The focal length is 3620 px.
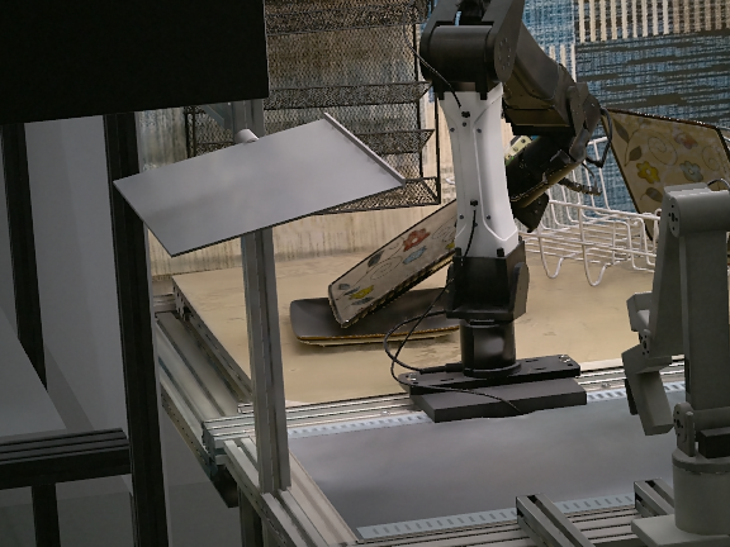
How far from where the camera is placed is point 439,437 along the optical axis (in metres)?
3.958

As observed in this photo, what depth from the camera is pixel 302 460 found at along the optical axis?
12.812 ft

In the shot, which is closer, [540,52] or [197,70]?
[197,70]

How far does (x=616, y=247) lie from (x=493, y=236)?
24.87 inches

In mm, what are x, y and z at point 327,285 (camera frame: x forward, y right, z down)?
(4667, -48, 16)

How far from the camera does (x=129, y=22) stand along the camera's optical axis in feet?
11.396

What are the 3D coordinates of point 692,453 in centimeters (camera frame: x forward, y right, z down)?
(332.6, 30.1, 16.6)

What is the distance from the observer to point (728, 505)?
10.854 feet

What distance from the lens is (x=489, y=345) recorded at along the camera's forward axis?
4.074 meters

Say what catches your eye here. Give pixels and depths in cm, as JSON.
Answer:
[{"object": "black mesh shelf", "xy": [293, 104], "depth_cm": 476.3}, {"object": "white dish rack", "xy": [553, 237], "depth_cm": 457.5}, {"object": "square floral plate", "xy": [415, 261], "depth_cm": 440.2}]

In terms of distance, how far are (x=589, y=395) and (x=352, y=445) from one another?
0.991 ft

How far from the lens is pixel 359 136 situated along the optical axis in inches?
189.62

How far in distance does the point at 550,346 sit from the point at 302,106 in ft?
2.132

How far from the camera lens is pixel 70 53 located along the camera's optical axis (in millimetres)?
3468

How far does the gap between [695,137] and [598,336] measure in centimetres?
31.5

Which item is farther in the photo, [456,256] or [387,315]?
[387,315]

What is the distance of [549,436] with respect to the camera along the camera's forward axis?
393.6cm

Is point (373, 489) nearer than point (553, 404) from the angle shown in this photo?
Yes
